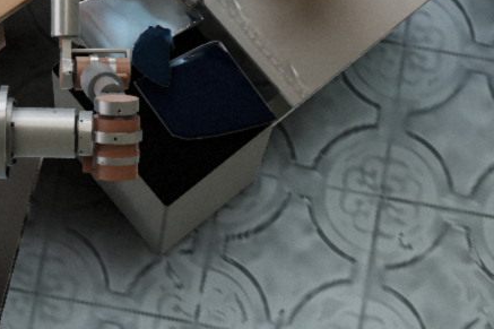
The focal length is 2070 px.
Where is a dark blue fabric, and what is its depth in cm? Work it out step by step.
Position in the image: (198, 113)
Endpoints: (167, 129), (244, 73)
Apparent span = √((244 − 167)² + (129 − 73)²) = 95 px
Physical span ≈ 20.8 cm
Depth = focal length × physical span ÷ apparent span = 2070 × 20.8 ÷ 95 = 453.2 cm
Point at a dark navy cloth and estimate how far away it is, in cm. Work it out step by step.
Position in the image: (154, 54)
Endpoints: (149, 79), (155, 26)
Apparent span = √((155 − 149)² + (79 − 26)²) = 53 px
Physical span ≈ 11.5 cm
Depth = focal length × physical span ÷ apparent span = 2070 × 11.5 ÷ 53 = 449.2 cm
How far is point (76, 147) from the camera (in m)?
3.888
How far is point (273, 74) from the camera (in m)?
4.381
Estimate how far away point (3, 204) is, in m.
4.650
